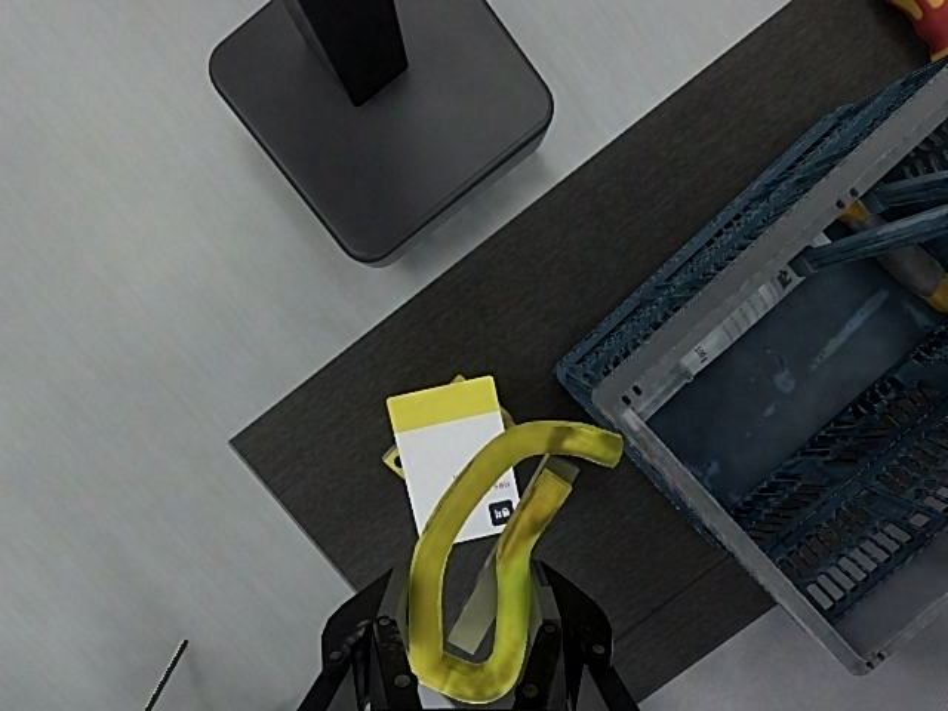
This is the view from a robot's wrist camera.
**Tell me the sideways offset of the blue grey crate located at 741,412 relative to the end effector. Use inches.**
With respect to the gripper tips, the lateral displacement of the blue grey crate located at 741,412 is 8.7 inches to the right.

**If the gripper moves 4.6 inches in the direction it points, is it still short of the blue grey crate located at 741,412, or not?**
yes

